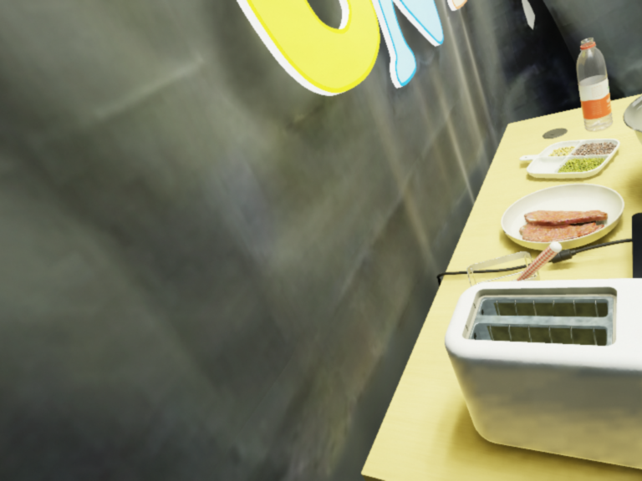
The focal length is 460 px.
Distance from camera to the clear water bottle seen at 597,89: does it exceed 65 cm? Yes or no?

Yes

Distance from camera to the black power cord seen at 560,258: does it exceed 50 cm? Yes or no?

Yes

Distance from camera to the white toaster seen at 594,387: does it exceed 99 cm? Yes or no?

No

